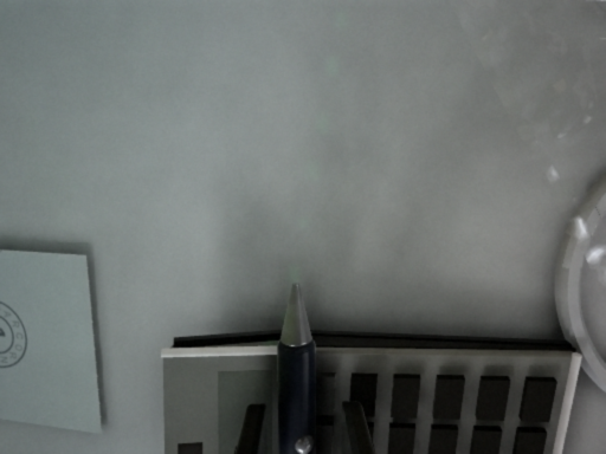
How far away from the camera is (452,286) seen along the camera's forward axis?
0.498 feet

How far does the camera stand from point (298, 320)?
13.8 cm

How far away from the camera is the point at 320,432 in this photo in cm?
15.2

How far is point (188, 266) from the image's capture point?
170mm

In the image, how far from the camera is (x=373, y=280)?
0.157 meters

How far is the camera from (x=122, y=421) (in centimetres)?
19.0

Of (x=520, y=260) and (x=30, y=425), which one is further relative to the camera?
(x=30, y=425)

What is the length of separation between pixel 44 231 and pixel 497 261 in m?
0.174

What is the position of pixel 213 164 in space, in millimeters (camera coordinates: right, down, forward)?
(-32, -23, 161)

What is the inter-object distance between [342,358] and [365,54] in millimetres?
101

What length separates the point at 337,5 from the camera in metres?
0.143

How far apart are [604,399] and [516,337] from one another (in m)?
0.035

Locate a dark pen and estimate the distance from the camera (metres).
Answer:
(296, 338), 0.138 metres

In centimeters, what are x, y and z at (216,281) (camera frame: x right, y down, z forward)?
(-3.3, 2.1, 16.9)

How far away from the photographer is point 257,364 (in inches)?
5.91

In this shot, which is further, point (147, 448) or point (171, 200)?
point (147, 448)

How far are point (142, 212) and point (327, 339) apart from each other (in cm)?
8.5

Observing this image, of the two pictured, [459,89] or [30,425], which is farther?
[30,425]
